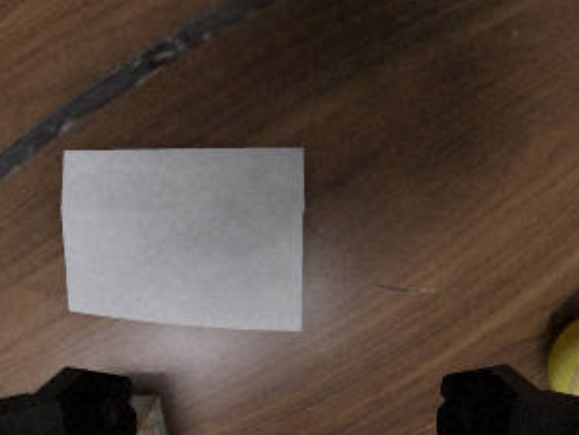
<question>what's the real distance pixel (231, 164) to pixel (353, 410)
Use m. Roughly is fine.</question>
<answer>0.18 m</answer>
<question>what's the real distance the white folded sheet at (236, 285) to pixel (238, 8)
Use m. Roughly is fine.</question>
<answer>0.17 m</answer>
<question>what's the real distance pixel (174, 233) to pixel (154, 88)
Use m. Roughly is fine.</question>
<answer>0.09 m</answer>
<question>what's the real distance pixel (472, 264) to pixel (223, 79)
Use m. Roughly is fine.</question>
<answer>0.19 m</answer>
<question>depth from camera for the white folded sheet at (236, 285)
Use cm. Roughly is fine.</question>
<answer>25 cm</answer>
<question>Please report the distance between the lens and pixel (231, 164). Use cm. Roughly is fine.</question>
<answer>24 cm</answer>
